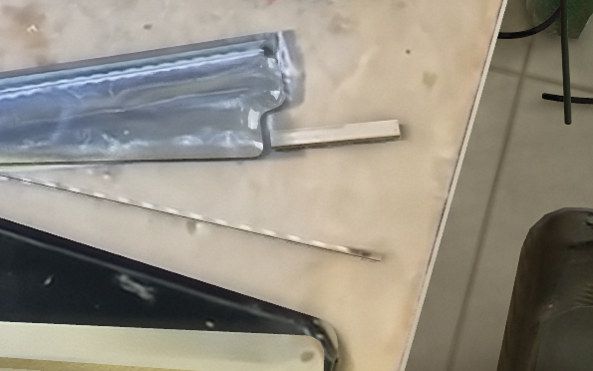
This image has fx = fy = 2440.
**Question:** I need to know which is nearer the camera, the surface at x=457, y=221 or the white light bar at x=310, y=136.
**Answer:** The white light bar at x=310, y=136 is closer to the camera.

**Question:** I need to know which is nearer the camera, the surface at x=524, y=298 or the long thin strip at x=147, y=205.
**Answer:** The long thin strip at x=147, y=205 is closer to the camera.

**Question:** I need to know which is nearer the camera, the surface at x=451, y=286 or the surface at x=391, y=58.
**Answer:** The surface at x=391, y=58 is closer to the camera.

**Question:** The surface at x=294, y=250 and the long thin strip at x=147, y=205: distance, in meters?
**Answer:** It's about 0.09 meters.

**Question:** Work out how far the surface at x=322, y=295 is from the camera's viewpoint. In meters, please.
**Answer:** Approximately 1.38 meters.

**Question:** Camera-to-surface at x=316, y=284 range, in meters?
**Answer:** It's roughly 1.38 meters from the lens.

